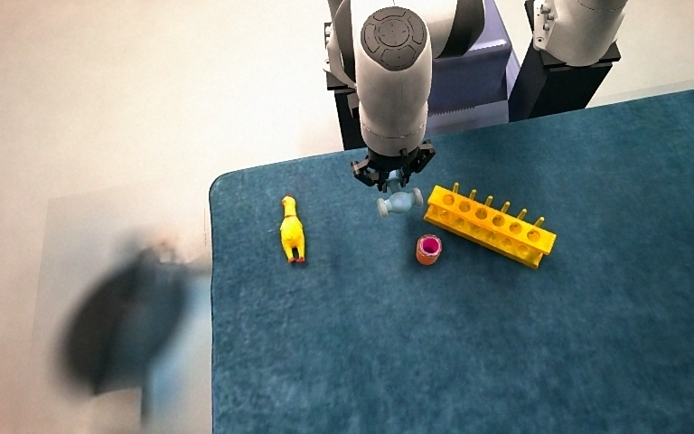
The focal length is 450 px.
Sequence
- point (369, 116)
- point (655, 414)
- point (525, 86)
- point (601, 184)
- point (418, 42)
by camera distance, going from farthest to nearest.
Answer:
point (525, 86) > point (601, 184) > point (655, 414) > point (369, 116) > point (418, 42)

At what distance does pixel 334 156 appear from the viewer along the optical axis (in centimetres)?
98.2

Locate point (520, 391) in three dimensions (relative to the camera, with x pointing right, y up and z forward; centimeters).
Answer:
(30.0, -30.0, 76.7)

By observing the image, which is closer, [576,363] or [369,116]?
[369,116]

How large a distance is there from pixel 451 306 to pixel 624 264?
335mm

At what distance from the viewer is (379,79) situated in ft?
1.534

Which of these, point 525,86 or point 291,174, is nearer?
point 291,174

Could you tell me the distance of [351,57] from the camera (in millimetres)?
520

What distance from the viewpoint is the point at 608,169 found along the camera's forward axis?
2.996 feet

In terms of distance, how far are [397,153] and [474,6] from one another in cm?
19.4

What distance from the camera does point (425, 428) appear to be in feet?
2.488

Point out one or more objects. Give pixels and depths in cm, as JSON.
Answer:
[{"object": "yellow rubber chicken", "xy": [293, 228], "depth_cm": 89.3}, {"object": "light blue toy hammer", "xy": [400, 199], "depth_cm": 73.4}, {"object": "yellow test tube rack", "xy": [506, 239], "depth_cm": 86.1}]

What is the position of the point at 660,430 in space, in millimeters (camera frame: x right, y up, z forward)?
(510, -348, 726)

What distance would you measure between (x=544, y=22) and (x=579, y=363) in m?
0.773

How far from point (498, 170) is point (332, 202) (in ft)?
1.160

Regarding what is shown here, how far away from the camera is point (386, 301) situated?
84.9 cm

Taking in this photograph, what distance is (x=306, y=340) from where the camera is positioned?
0.835 meters

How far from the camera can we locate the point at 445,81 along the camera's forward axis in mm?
1092
